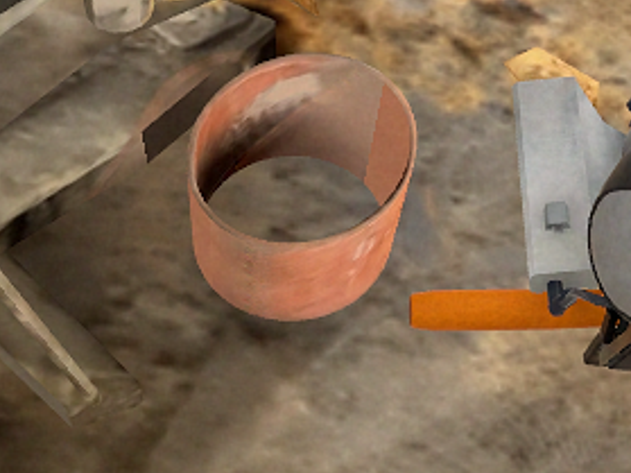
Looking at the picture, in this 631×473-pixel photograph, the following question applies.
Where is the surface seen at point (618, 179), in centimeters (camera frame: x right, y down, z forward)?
(14.2, -2.7, 72.7)

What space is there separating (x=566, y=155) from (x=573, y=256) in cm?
6.7

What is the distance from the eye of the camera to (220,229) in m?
0.966

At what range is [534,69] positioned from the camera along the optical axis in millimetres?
1144

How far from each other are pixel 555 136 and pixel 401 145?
0.495ft

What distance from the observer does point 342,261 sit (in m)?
0.981

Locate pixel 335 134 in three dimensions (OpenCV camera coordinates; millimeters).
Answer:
(14, -73, 1090)

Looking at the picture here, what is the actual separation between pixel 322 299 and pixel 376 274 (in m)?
0.051

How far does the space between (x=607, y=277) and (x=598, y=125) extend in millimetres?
175

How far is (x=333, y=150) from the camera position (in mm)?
1108

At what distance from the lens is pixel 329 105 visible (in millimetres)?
1062

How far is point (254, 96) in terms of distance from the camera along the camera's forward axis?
104.5cm

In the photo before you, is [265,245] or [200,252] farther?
[200,252]

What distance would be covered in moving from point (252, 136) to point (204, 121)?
0.084 meters

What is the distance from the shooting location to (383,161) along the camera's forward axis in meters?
1.062

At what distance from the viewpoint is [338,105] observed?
41.64 inches

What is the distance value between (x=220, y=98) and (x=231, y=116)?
35mm

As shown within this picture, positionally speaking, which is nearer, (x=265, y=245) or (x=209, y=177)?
(x=265, y=245)

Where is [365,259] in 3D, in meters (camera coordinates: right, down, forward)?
(0.032, 0.015, 1.001)

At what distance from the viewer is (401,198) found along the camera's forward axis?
3.203 feet
